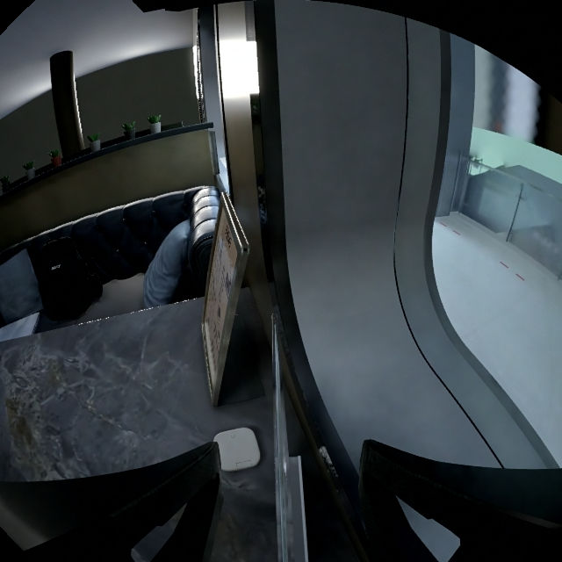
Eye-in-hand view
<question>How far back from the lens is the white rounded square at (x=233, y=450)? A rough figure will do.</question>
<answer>0.33 m.</answer>
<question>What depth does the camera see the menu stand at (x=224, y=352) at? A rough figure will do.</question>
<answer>0.32 m.</answer>
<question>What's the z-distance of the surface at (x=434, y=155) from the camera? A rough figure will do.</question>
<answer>0.28 m.</answer>
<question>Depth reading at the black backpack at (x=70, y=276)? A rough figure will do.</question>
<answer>0.99 m.</answer>
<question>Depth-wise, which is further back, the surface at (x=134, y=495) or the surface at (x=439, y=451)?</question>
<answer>The surface at (x=439, y=451).</answer>
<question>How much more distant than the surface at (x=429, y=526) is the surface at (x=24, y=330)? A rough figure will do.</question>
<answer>0.75 m.</answer>
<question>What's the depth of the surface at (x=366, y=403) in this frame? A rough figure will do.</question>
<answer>0.27 m.</answer>
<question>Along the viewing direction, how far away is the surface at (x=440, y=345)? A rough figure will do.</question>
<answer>0.32 m.</answer>
